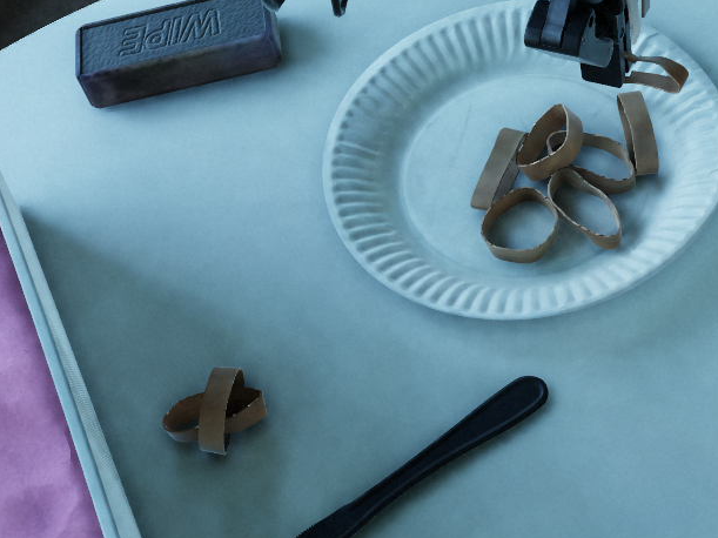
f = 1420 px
Next, the distance between the black plastic knife near 519,392 and the black eraser block near 253,33. (Unit: mm)
Answer: 288 mm
From where this photo was taken, how far away is the rubber band near 552,165 in mm?
Answer: 773 mm
Distance of the surface at 524,402 from the lens in mm?
Answer: 716 mm
How far would I have to move to get from the rubber band near 552,165 to the surface at 524,402 in a straight line in mm?
Answer: 137 mm
Nearer to camera: the black plastic knife near 519,392, or the black eraser block near 253,33?
Answer: the black plastic knife
